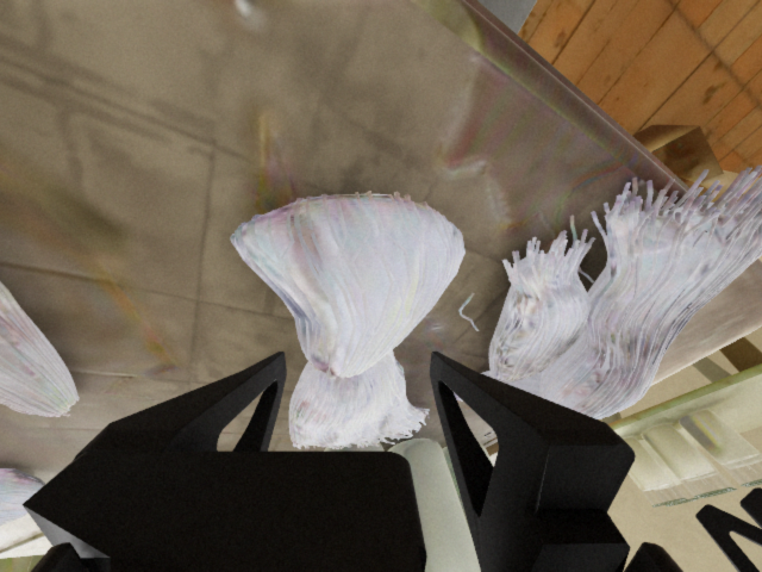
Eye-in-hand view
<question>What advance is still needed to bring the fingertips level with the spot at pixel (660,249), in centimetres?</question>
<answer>1.9</answer>
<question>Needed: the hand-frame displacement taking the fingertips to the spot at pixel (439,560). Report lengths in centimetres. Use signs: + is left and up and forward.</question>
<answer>-7.7, -24.6, 2.8</answer>
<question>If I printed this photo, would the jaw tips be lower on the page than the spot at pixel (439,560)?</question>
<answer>no</answer>
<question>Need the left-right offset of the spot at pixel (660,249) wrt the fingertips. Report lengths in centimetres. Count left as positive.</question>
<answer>-15.4</answer>
